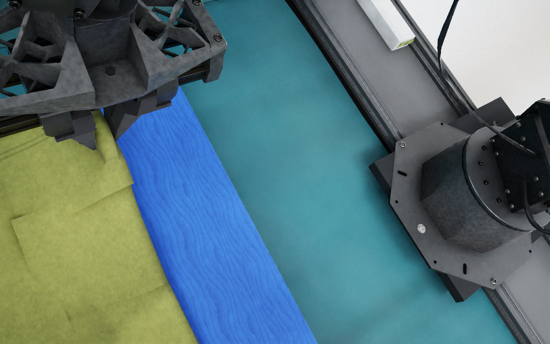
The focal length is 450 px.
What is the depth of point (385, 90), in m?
0.634
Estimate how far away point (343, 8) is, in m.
0.672
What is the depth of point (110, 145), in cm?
32.7
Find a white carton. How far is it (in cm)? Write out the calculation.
Pixel: (396, 32)
Endpoints: (375, 27), (398, 11)
Size in the image = √((398 - 375)² + (27 - 11)²) = 28 px
Actual size ≈ 4.1 cm
Distance = focal length × actual size / size in the image = 450 × 4.1 / 28 = 65.9 cm
